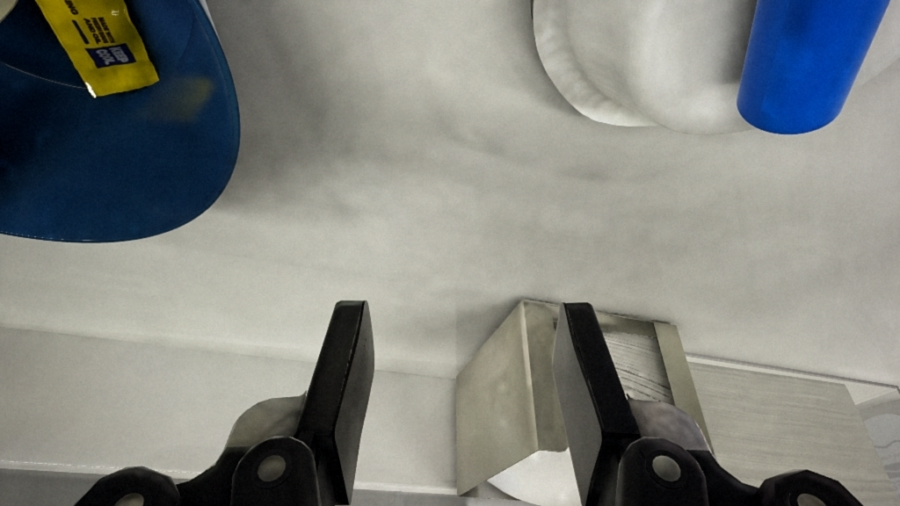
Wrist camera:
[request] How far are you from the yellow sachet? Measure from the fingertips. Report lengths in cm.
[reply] ~18.2 centimetres
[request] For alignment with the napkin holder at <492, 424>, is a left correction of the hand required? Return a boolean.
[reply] false
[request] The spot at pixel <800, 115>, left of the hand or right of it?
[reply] right
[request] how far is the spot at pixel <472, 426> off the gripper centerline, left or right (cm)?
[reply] right: 1.6 centimetres
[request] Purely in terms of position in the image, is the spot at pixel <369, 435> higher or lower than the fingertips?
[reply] lower
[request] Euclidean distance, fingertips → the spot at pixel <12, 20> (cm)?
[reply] ~22.1 centimetres
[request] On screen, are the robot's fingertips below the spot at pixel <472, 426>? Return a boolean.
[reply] false
